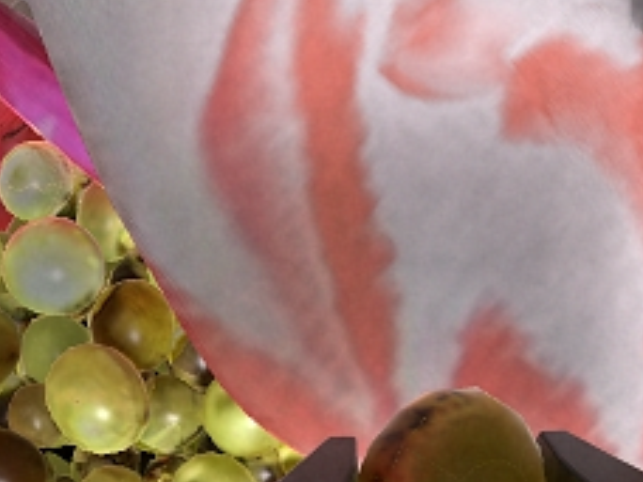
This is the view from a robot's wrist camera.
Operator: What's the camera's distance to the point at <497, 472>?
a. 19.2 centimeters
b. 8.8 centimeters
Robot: b. 8.8 centimeters
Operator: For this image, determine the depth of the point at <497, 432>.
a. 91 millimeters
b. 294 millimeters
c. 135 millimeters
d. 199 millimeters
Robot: a. 91 millimeters
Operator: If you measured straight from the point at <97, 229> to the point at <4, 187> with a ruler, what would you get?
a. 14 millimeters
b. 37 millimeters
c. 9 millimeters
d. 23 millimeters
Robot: b. 37 millimeters
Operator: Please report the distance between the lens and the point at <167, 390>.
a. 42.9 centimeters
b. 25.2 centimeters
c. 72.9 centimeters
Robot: b. 25.2 centimeters
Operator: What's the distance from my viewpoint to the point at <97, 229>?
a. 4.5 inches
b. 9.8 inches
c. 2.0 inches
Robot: b. 9.8 inches
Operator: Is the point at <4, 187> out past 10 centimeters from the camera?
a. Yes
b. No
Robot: a. Yes
